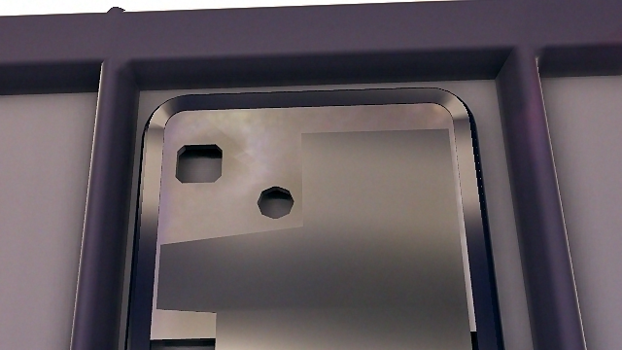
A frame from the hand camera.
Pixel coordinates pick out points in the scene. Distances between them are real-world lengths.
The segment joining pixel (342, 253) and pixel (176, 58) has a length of 6 centimeters.
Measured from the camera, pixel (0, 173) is 16 centimeters away.
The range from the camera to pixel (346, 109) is 16 centimeters.
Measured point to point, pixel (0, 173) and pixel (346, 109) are 8 centimeters apart.
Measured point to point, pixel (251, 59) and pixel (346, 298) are 6 centimeters apart.
